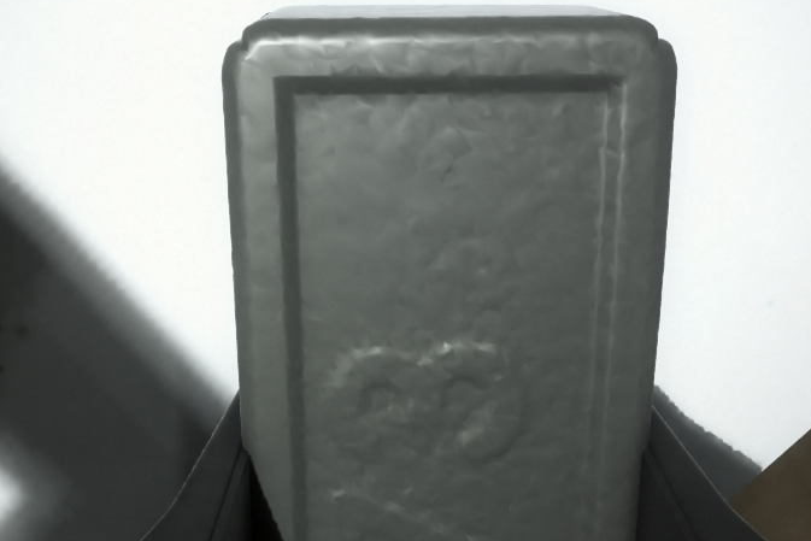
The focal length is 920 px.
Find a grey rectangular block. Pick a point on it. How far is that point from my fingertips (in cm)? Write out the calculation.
Where the fingertips would meet: at (443, 410), depth: about 13.0 cm
Grey rectangular block: at (427, 157), depth: about 10.2 cm
Ahead = object depth - fingertip depth = 10.2 - 13.0 = -2.8 cm
Right of the fingertips: about -0.4 cm
Down from the fingertips: about -3.3 cm
Total distance = sqrt(ahead^2 + right^2 + down^2) = sqrt((-2.8)^2 + (-0.4)^2 + (-3.3)^2) = 4.3 cm
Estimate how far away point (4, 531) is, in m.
0.17
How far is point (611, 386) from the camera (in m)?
0.11
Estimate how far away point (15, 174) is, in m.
0.15
